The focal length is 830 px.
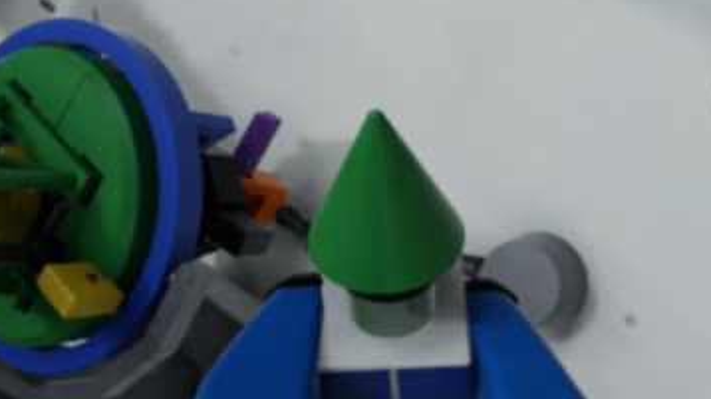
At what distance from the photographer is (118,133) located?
0.23 m

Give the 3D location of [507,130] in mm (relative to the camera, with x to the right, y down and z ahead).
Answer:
(56, -25, 301)

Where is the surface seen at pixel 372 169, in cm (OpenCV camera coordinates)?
(0.2, -0.4, 10.3)

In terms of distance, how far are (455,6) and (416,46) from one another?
0.02 m

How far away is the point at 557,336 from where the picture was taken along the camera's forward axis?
0.946 ft

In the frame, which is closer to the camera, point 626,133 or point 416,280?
point 416,280

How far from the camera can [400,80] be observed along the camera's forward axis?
32.6 centimetres

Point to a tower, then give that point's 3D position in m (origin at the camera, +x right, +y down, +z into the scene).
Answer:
[48,171], at (-0.081, -0.008, 0.225)

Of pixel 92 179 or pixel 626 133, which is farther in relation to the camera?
pixel 626 133

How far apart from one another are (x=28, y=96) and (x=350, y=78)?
13.1 centimetres

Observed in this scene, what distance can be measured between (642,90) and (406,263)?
197 millimetres

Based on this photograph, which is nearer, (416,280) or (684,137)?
(416,280)

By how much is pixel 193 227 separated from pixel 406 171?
0.14 meters

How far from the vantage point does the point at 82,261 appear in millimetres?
233

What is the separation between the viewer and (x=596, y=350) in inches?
11.05

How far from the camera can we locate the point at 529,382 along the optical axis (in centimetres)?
10.9

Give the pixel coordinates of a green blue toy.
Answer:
(384, 215)

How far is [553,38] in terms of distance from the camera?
293mm

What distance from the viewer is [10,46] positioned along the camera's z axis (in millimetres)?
265
